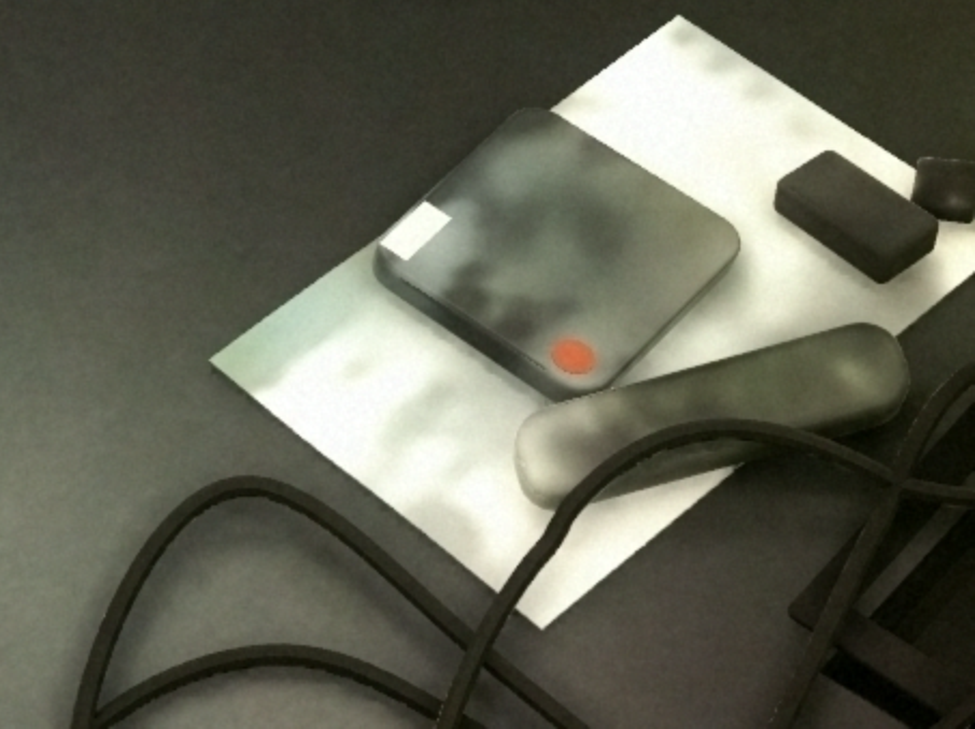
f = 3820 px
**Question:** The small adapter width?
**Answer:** 2.5 cm.

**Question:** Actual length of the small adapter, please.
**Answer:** 4.6 cm.

